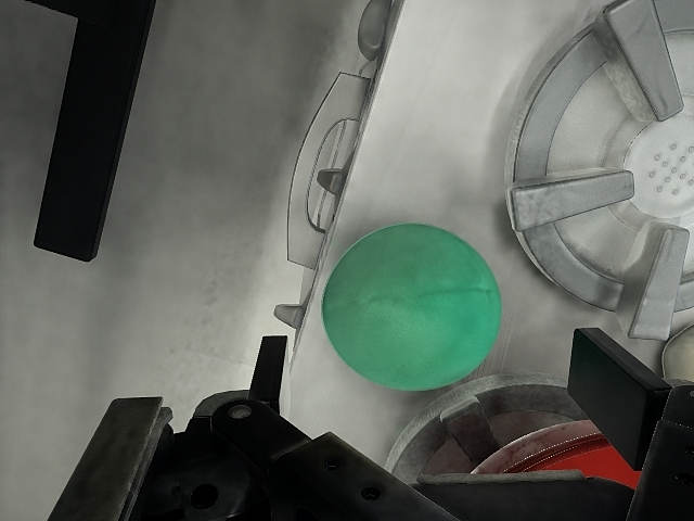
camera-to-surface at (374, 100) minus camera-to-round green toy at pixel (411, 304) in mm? My estimate is 39 millimeters.
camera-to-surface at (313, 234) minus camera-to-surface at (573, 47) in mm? My estimate is 141 millimeters.
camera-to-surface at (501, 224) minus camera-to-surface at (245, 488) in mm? My estimate is 130 millimeters.
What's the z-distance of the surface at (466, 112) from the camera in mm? The depth is 225 millimeters.
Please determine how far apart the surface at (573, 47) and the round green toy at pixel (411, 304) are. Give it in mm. It's about 119 millimeters.
